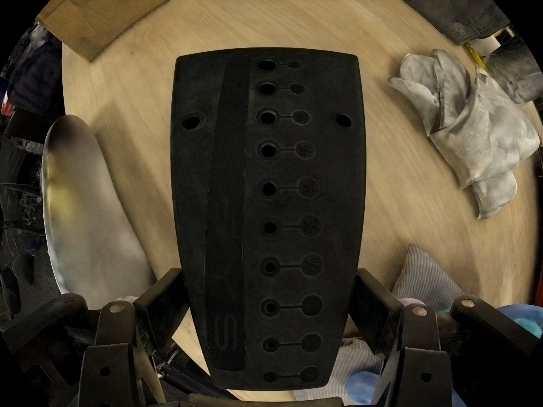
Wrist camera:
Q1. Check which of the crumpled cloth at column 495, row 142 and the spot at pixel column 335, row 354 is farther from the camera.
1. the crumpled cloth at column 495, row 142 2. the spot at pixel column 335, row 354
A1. 1

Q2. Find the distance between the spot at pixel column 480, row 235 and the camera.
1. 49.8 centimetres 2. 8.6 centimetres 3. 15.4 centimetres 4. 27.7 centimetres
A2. 3

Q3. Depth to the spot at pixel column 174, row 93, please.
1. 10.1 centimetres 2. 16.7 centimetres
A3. 1

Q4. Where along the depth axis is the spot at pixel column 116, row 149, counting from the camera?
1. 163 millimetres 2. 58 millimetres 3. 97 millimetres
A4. 1

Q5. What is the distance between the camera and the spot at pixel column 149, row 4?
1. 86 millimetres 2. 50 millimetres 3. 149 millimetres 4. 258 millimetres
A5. 3

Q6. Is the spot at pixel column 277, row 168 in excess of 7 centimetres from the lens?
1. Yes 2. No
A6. 1

